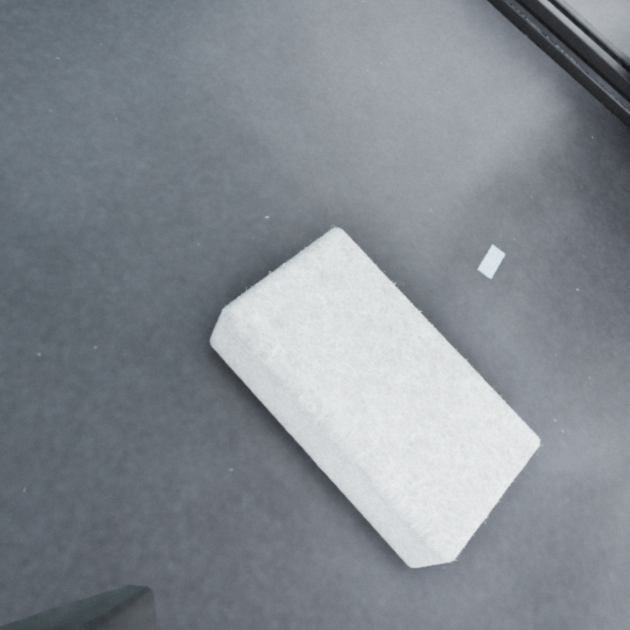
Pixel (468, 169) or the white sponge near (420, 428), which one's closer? The white sponge near (420, 428)
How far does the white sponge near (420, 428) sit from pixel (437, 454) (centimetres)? 1.0 centimetres
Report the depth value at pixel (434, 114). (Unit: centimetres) 31.8 centimetres
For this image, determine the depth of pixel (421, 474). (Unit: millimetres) 199 millimetres
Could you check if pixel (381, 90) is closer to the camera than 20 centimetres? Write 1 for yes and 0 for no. 0
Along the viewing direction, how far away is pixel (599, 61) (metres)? 0.352 metres
